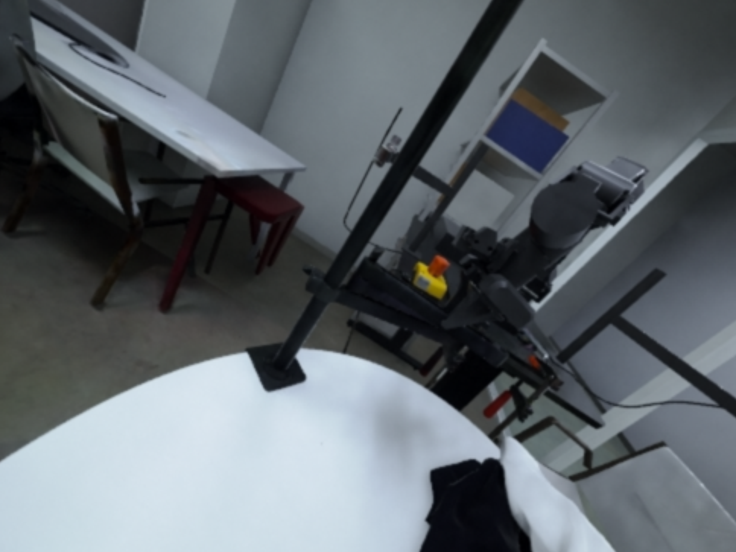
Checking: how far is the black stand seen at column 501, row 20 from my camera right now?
27.2 centimeters

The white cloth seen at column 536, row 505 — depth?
39.5 centimeters

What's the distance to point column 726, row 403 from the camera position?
60.1 centimeters

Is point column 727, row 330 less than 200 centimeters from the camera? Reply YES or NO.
YES

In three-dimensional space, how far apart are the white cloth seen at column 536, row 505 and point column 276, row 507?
34.2 centimeters

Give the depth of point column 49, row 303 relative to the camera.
107.7 centimeters

